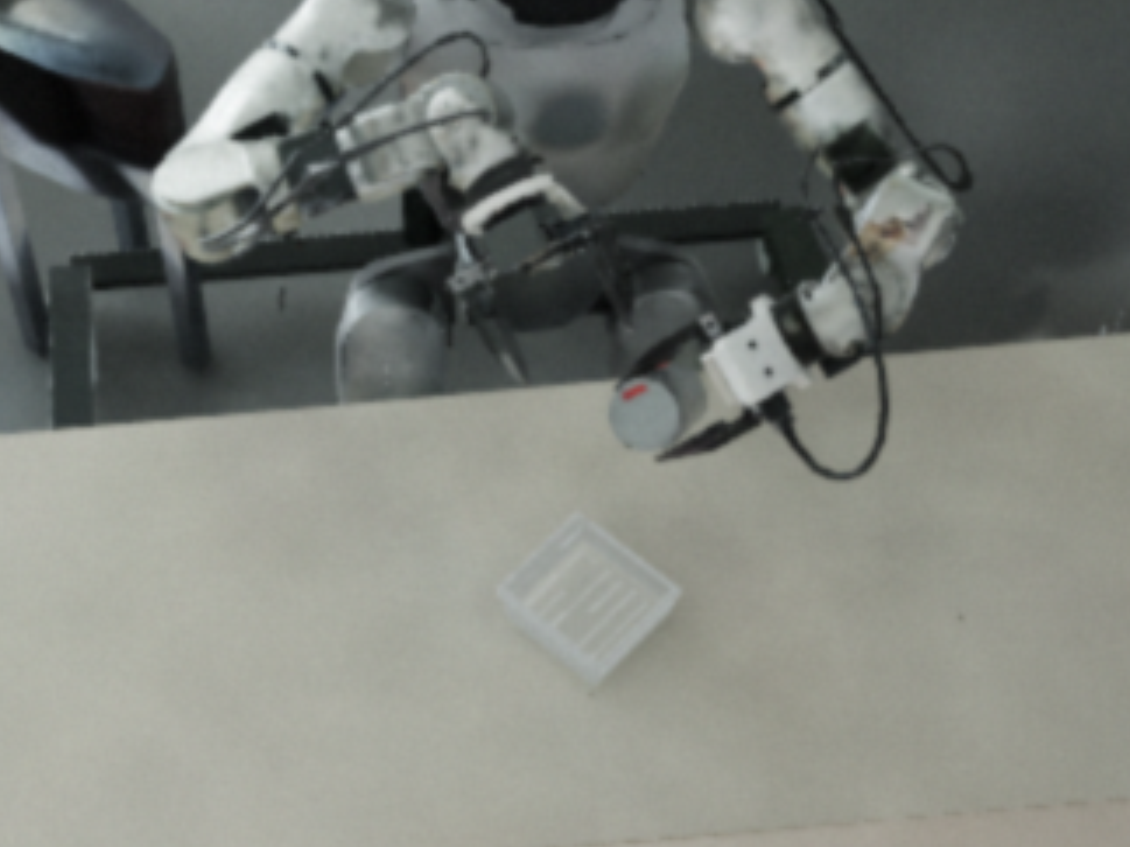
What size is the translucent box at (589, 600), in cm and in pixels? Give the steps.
True span ≈ 10.1 cm
Opposite edges: (531, 553), (639, 640)
Span in pixels = √((639 − 531)² + (640 − 553)²) = 139 px
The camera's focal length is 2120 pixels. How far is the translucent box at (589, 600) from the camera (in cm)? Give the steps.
Depth = focal length × true span / span in pixels = 2120 × 10.1 / 139 = 154.0 cm
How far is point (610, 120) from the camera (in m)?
1.540
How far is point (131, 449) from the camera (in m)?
1.680
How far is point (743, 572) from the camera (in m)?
1.592
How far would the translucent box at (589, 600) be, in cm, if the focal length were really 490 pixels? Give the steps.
Depth = focal length × true span / span in pixels = 490 × 10.1 / 139 = 35.6 cm
